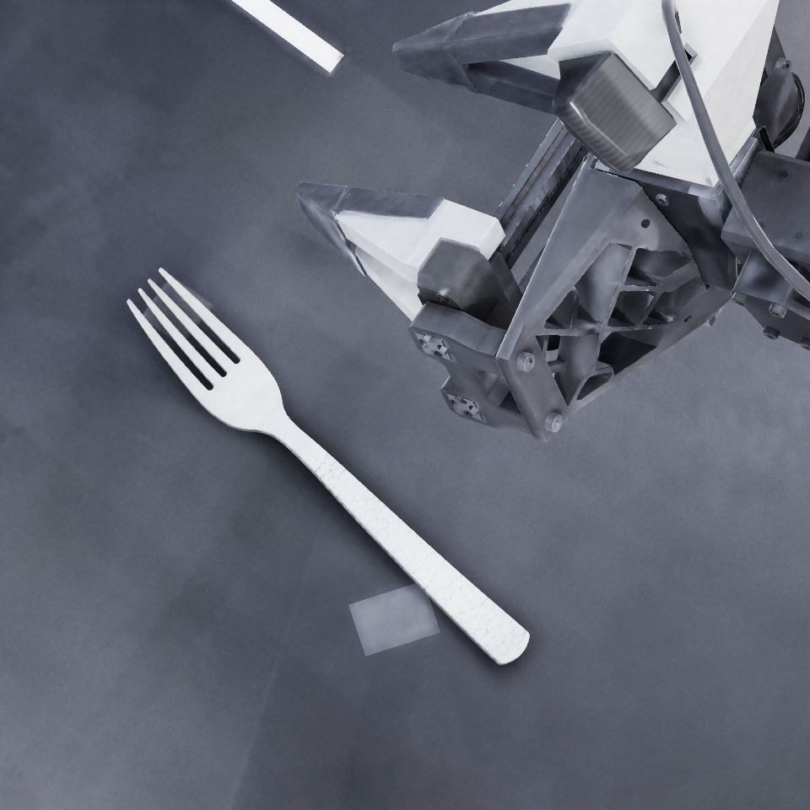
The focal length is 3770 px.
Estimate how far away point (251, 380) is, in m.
1.342
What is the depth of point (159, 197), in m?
1.360
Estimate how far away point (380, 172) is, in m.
1.365
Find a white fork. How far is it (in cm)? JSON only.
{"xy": [240, 402], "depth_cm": 134.0}
